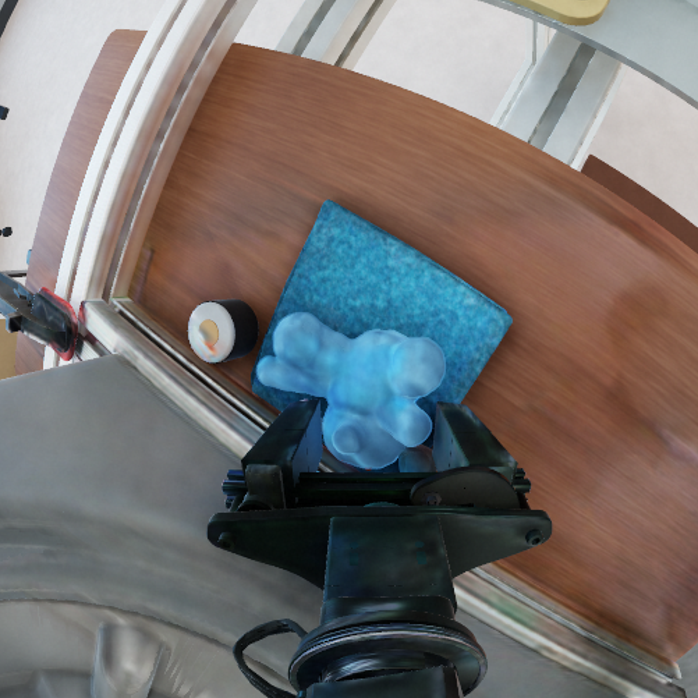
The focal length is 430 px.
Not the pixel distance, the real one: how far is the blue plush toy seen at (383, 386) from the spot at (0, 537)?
Approximately 16.1 centimetres.
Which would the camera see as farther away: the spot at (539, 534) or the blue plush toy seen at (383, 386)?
The blue plush toy seen at (383, 386), by depth.
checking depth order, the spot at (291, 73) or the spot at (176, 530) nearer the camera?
the spot at (176, 530)
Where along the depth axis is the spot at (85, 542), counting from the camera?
That's 12.6 centimetres.
